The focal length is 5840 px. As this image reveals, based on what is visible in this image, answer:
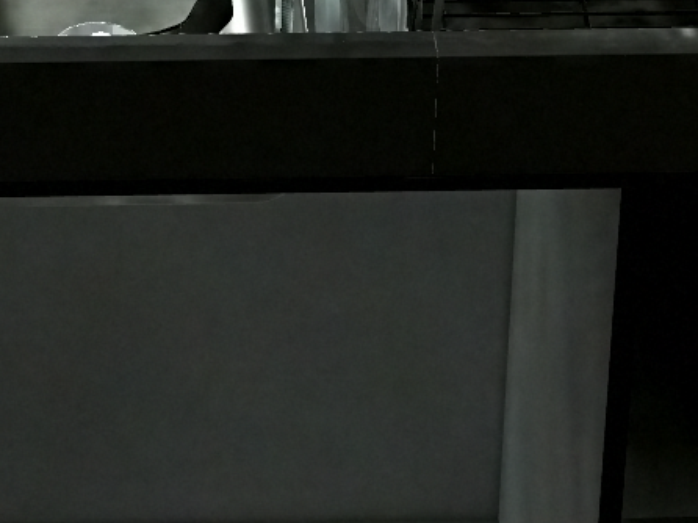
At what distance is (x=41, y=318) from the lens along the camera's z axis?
5.134 meters

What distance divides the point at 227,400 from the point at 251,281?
0.418 feet

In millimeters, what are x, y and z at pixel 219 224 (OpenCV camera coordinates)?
(-113, -32, 5095)

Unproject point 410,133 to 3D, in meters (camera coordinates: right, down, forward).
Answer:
(0.046, -0.095, 4.343)

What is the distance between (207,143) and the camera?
433.4cm

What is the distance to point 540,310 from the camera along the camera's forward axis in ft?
16.186

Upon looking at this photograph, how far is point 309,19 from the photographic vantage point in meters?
4.548

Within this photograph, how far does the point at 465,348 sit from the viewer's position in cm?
518.7

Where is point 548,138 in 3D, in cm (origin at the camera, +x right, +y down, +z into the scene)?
(14.9, -9.2, 435.5)

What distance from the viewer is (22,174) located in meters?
4.337

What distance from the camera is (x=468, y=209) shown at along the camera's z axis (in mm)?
5106

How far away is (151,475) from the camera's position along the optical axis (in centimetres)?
523.5

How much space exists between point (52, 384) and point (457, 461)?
0.376m

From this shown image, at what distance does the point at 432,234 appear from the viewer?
5.117m

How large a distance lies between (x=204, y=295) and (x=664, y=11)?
0.781 m
